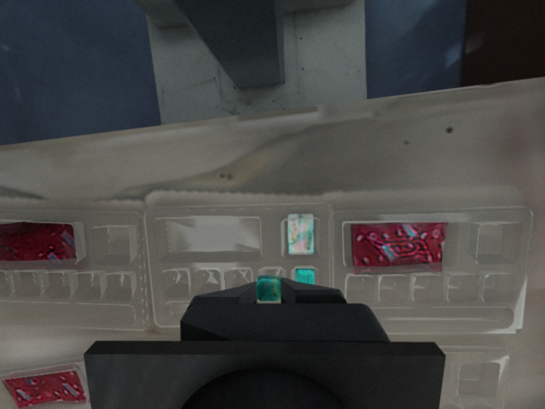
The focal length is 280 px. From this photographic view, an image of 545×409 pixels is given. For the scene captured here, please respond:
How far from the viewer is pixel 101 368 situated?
81 mm

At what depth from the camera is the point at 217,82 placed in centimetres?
67.5

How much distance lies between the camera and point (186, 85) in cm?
67.9

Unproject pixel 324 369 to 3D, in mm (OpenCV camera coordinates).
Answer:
(15, 47, 81)

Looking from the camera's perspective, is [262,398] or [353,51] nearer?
[262,398]

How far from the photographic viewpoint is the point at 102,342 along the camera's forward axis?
8.5 cm

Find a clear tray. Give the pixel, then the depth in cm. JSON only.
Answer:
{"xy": [108, 249], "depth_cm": 24.7}

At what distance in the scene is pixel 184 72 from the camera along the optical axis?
67.5cm

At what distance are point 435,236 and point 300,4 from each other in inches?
23.65

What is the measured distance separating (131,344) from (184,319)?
0.019 metres

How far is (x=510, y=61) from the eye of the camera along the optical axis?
68.5 cm

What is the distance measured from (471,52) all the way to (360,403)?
1.057 m

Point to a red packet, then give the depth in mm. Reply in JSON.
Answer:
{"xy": [424, 238], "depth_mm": 222}

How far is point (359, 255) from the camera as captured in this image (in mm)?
225

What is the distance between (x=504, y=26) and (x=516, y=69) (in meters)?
0.127

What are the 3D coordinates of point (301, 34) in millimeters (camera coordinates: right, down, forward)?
(66, -388, 648)

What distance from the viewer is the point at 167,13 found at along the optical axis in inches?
23.60

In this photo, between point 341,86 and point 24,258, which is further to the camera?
point 341,86

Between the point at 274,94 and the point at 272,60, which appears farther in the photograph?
the point at 274,94
